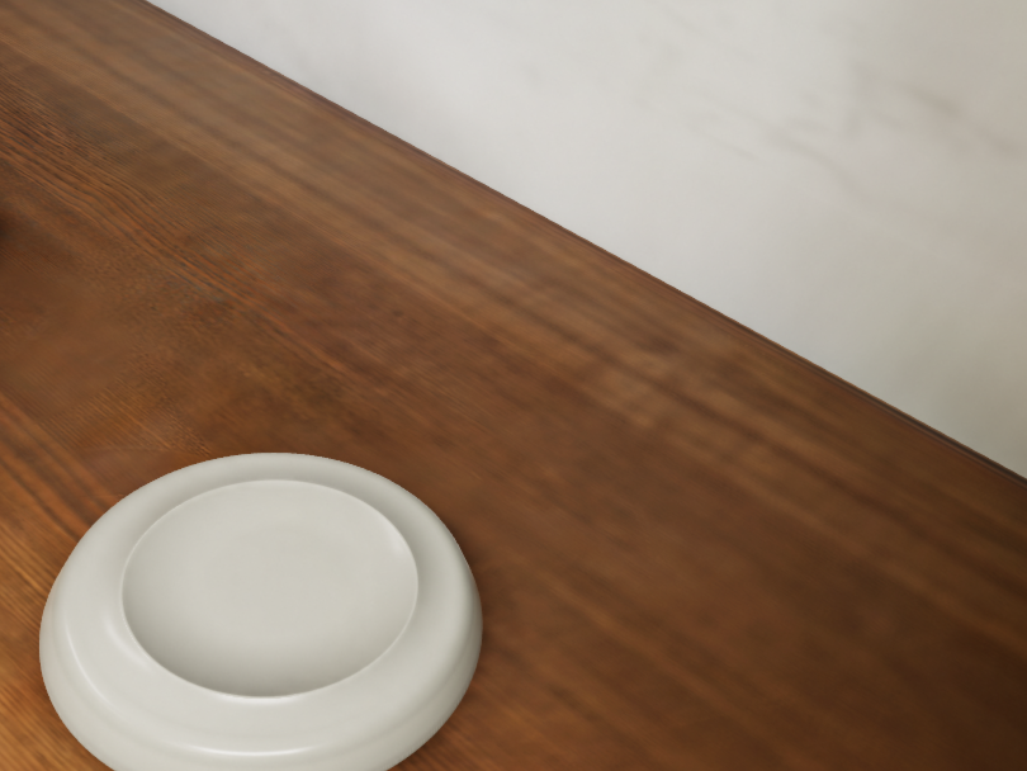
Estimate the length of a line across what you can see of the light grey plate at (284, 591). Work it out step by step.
Actual size ~ 17.6 cm
Edge pixels: (40, 629), (483, 629)
Size in pixels = 483 - 40 = 443 px
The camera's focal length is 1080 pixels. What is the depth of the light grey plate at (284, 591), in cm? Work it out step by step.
Distance = focal length * actual size / size in pixels = 1080 * 17.6 / 443 = 42.9 cm
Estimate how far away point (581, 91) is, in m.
0.731
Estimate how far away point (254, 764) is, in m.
0.402
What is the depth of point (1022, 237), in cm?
60.5
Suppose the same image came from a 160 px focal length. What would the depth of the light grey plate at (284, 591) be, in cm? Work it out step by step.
Distance = focal length * actual size / size in pixels = 160 * 17.6 / 443 = 6.4 cm
